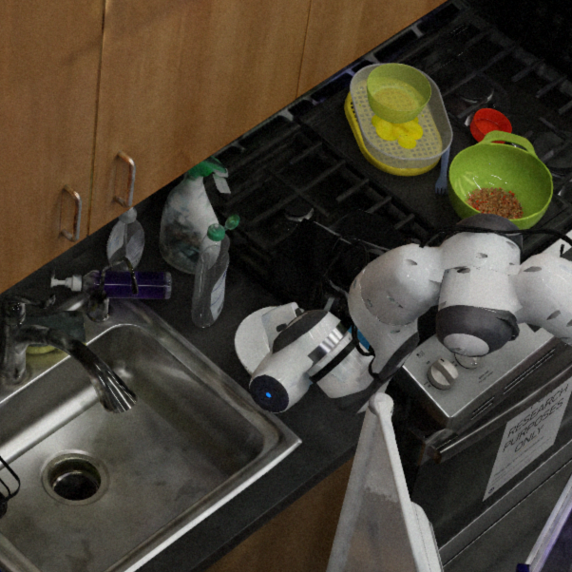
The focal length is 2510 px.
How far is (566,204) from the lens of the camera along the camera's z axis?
450.7 cm

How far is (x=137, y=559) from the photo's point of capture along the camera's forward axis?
4.022 meters

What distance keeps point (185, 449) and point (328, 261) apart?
40.9 cm

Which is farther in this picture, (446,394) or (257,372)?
(446,394)

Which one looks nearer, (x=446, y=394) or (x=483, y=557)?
(x=446, y=394)

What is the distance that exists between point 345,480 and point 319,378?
47.9 centimetres

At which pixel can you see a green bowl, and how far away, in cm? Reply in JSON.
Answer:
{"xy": [502, 168], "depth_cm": 450.8}

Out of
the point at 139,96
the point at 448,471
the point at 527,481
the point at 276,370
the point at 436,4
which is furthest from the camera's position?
the point at 527,481

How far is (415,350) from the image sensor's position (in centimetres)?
427.4

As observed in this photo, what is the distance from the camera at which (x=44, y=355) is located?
4.280m

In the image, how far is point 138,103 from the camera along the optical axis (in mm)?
3667

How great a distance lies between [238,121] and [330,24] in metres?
0.214

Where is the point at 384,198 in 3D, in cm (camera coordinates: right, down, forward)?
(17.5, -15.6, 446.9)

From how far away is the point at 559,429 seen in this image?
4858 mm

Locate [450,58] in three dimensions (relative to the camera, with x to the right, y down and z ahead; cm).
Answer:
(31.6, -43.7, 481.8)

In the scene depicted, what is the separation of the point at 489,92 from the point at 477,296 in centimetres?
117.1

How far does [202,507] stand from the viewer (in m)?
4.103

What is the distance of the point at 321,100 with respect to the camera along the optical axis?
4621 mm
